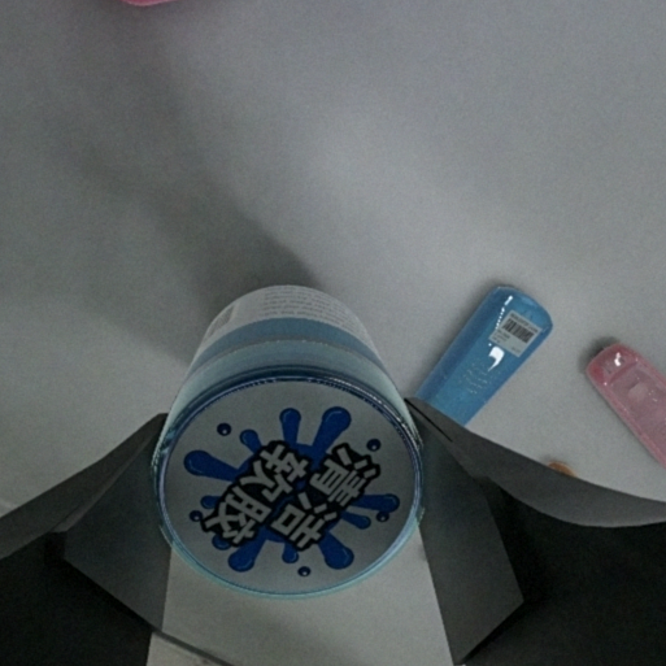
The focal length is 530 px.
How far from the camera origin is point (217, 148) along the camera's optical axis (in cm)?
19.0

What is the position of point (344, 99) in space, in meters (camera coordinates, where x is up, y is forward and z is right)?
(0.083, 0.189, 0.004)

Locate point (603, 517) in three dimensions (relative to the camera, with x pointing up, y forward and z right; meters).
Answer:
(-0.022, 0.065, 0.032)

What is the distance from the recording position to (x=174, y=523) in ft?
0.398

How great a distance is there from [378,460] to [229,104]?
0.135m

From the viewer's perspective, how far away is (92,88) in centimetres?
17.7

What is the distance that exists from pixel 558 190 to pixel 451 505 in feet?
0.508

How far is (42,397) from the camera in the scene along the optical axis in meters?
0.219

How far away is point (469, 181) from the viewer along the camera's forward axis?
206 mm

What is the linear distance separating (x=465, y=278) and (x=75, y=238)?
155mm

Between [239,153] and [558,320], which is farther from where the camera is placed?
[558,320]

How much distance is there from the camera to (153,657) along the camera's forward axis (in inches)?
11.14

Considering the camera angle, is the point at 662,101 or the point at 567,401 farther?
the point at 567,401

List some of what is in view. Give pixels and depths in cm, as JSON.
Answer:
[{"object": "blue round jar", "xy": [230, 326], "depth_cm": 14.8}, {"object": "translucent blue case", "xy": [488, 361], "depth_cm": 22.4}]

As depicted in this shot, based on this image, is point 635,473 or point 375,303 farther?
point 635,473

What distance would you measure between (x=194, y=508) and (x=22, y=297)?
5.24 inches

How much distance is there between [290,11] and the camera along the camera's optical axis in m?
0.176

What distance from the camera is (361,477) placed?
12.1cm
